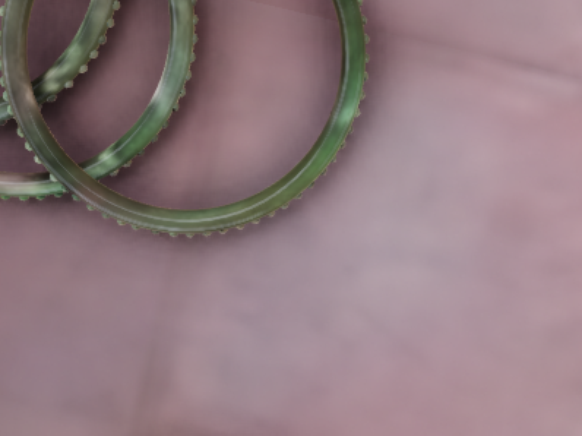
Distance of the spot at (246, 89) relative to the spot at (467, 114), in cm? 3.6cm
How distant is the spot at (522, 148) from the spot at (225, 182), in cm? 4.8cm
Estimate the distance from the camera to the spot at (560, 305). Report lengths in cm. 14.1cm
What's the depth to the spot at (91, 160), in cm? 13.4cm
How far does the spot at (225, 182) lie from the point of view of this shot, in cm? 13.9cm
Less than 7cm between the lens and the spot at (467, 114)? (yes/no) no
